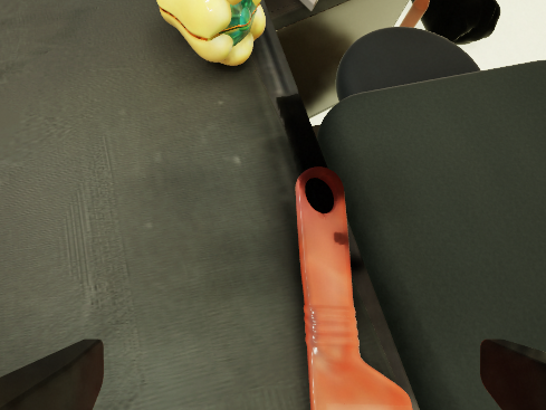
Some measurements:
Test item: indicate whether the red toy knife @ (336, 407) is located left or right of the gripper. Right
Measure the gap from the fingertips to the point at (194, 245). 81 millimetres
is the point at (150, 407) more right than the gripper fingers Nope
